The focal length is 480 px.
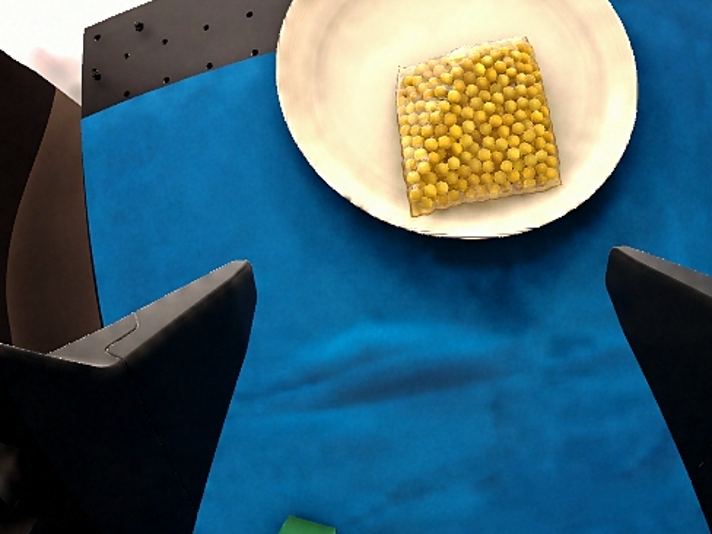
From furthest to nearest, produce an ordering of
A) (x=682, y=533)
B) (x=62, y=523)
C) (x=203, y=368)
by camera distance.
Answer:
(x=682, y=533), (x=203, y=368), (x=62, y=523)

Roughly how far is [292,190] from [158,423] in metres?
0.199

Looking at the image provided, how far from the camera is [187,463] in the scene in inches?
3.05

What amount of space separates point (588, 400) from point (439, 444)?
0.084 meters

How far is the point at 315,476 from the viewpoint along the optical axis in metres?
0.245

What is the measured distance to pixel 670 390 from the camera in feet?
0.261

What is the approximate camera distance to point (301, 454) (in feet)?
0.808

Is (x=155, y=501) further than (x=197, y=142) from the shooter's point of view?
No

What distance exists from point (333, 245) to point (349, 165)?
43mm

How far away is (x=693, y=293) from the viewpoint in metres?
0.071

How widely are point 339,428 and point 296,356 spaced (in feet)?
0.145

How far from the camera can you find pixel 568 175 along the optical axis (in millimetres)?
237

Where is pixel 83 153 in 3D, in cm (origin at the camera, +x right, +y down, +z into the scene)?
(-17.8, -7.0, 27.2)

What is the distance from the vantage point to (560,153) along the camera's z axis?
0.790 ft

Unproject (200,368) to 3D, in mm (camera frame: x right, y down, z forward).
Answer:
(-29, 19, 84)

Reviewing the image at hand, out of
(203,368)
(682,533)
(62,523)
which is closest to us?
(62,523)

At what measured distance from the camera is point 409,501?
23.9 centimetres

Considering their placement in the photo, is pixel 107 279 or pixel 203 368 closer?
pixel 203 368

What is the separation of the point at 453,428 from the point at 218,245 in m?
0.160

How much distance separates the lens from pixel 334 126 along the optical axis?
253 mm

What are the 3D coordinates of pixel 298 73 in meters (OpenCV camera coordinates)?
(-0.033, -0.106, 0.249)

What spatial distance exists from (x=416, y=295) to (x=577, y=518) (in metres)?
0.162
